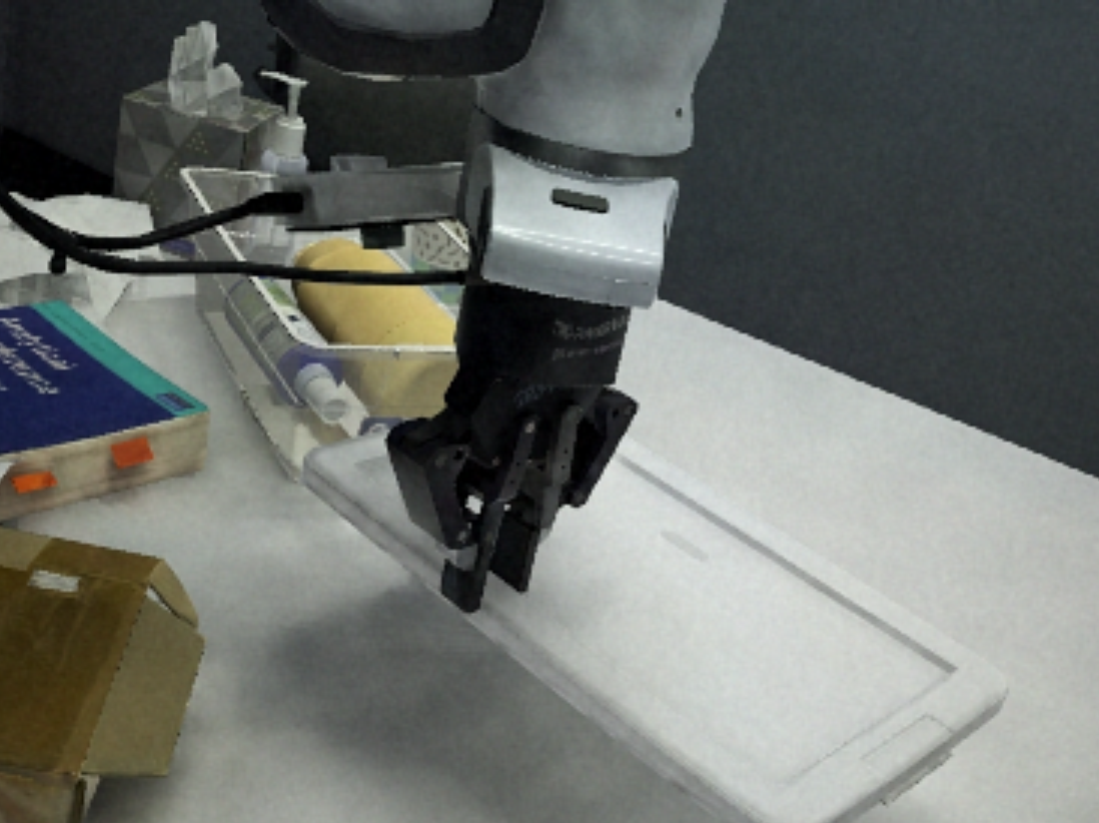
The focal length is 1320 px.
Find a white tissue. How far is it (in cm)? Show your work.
Position in the image: (223, 94)
Opposite edges: (180, 36), (215, 110)
Span in the image = √((215 − 180)² + (110 − 36)²) = 82 px
Actual span ≈ 6.8 cm
Depth = focal length × actual span / span in the image = 1320 × 6.8 / 82 = 109.5 cm
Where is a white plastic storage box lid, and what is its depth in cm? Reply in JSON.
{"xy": [746, 647], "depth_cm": 63.6}
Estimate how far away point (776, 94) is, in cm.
230.2
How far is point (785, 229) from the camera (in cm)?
236.1
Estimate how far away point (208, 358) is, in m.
1.02
